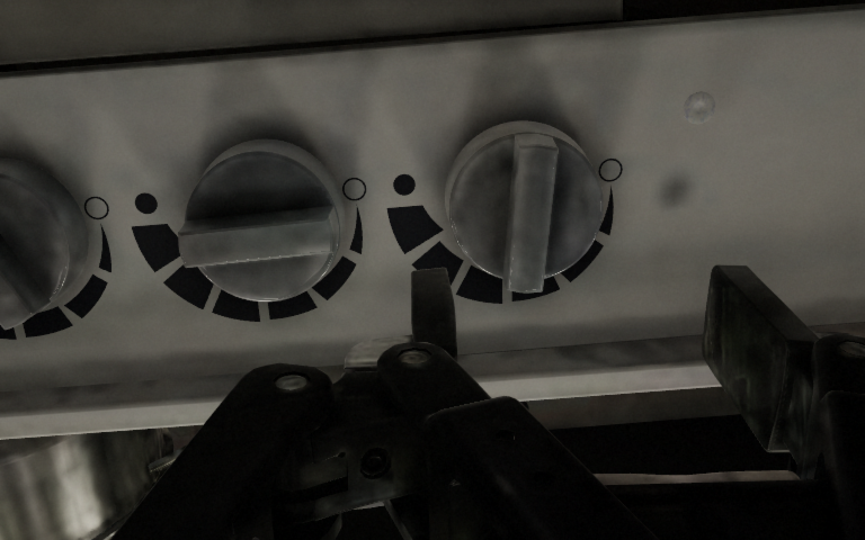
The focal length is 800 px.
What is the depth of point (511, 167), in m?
0.207
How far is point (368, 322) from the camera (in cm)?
23.6
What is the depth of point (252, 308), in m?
0.233
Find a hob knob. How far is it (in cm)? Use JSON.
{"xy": [285, 197], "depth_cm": 20.8}
